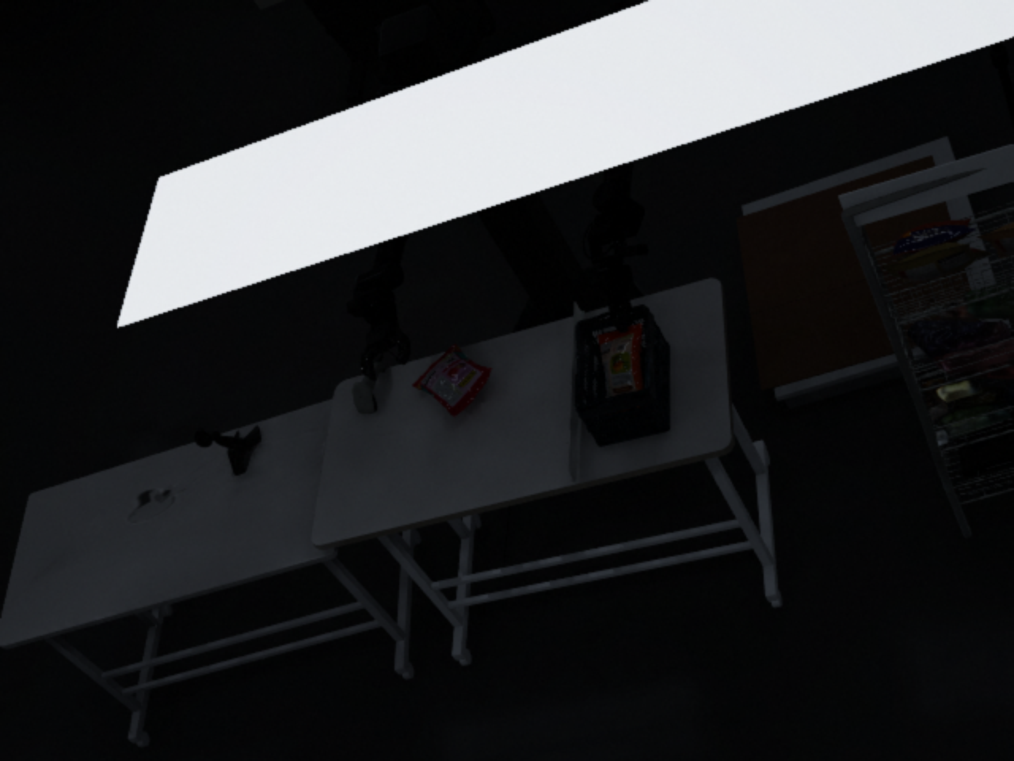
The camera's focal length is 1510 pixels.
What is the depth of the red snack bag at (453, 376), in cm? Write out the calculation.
Actual span: about 15.1 cm
Opposite edges: (437, 399), (468, 358)
Span in pixels = sqrt((468 - 437)^2 + (399 - 358)^2) = 51 px
Distance = focal length * actual span / span in pixels = 1510 * 15.1 / 51 = 447.1 cm
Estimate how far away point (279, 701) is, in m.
4.862
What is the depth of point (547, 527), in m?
4.837
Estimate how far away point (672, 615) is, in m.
4.415
